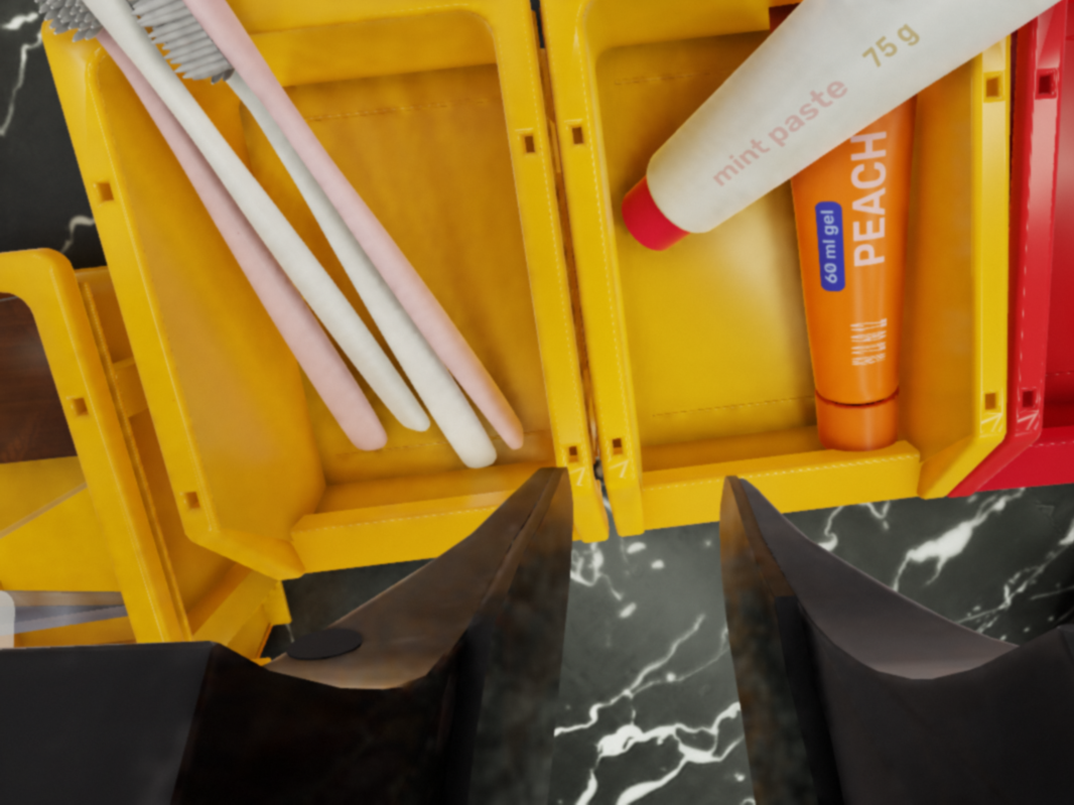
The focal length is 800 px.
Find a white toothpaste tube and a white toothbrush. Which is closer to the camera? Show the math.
White toothpaste tube: pixel (867, 70), depth ≈ 20.0 cm
White toothbrush: pixel (407, 409), depth ≈ 28.7 cm
Compare the depths: 20.0 < 28.7
Closer: white toothpaste tube
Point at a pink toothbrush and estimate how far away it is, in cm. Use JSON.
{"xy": [210, 24], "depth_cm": 17.1}
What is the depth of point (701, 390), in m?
0.31
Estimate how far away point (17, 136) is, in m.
0.28
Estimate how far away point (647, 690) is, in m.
0.34
